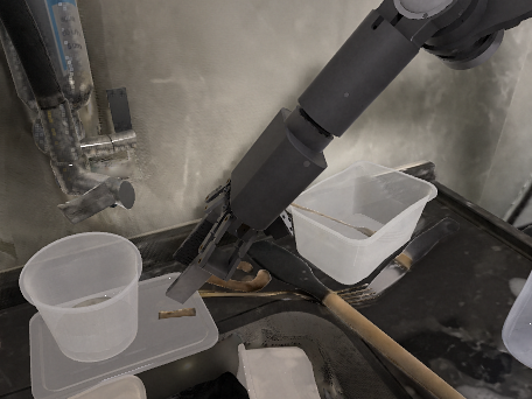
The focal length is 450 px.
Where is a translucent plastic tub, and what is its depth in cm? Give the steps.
Position in the image: (99, 270)
Opposite edges: (58, 240), (129, 344)
Apparent size = √((129 − 58)² + (344 − 240)²) = 126 px
Real size ≈ 12.7 cm
Depth = focal length × real size / apparent size = 450 × 12.7 / 126 = 45.4 cm
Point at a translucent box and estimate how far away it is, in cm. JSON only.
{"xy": [275, 387], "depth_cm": 47.8}
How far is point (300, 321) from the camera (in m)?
0.55
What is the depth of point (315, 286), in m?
0.52
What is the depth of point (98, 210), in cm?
33.8
